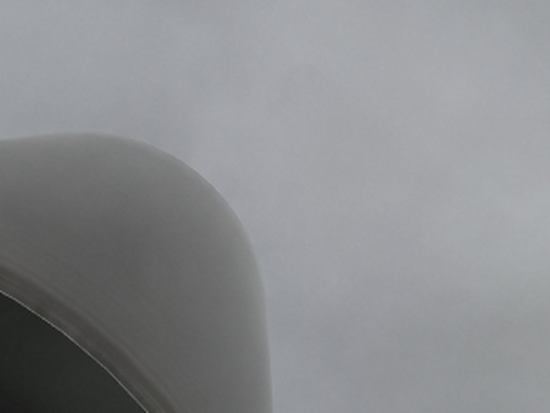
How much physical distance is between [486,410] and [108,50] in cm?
12.3

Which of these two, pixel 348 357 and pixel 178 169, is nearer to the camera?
pixel 178 169

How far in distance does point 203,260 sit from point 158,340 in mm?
38

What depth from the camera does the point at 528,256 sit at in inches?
9.90

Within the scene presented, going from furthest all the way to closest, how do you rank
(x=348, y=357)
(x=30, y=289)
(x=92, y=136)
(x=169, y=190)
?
(x=348, y=357)
(x=92, y=136)
(x=169, y=190)
(x=30, y=289)

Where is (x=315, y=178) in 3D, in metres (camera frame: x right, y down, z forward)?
(0.009, -0.007, 0.257)

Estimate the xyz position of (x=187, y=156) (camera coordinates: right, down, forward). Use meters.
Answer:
(-0.021, -0.012, 0.260)

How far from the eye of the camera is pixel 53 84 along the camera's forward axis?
0.265 metres

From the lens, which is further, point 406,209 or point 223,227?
point 406,209

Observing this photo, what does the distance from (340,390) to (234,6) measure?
0.314 ft

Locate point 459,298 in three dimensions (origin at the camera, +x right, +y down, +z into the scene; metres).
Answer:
(0.042, 0.021, 0.251)

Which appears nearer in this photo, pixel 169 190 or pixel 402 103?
pixel 169 190

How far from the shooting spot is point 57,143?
0.151 metres

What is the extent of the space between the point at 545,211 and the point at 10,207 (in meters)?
0.174

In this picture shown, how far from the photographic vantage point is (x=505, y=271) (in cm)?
25.1

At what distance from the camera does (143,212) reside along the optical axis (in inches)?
5.10

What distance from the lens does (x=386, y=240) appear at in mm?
254

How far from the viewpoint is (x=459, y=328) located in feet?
0.818

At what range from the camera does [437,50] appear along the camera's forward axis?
0.261 metres

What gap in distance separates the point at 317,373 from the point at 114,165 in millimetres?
116

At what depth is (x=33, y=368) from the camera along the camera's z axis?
195mm

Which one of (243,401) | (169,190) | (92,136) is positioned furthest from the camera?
(92,136)

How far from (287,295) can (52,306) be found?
0.169 metres
